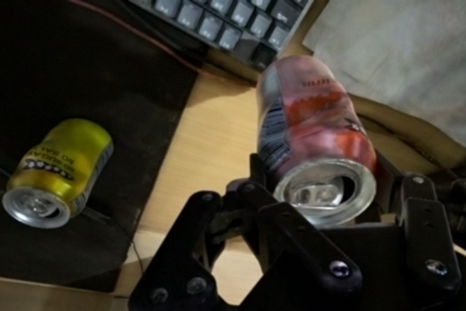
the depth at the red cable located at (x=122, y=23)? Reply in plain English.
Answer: The z-distance from the camera to the red cable located at (x=122, y=23) is 259 mm.
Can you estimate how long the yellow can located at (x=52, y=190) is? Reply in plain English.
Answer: Tip to tip, the yellow can located at (x=52, y=190) measures about 122 mm.
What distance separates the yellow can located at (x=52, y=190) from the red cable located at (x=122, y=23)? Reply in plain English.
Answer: A straight line from the yellow can located at (x=52, y=190) to the red cable located at (x=122, y=23) would be 167 mm long.
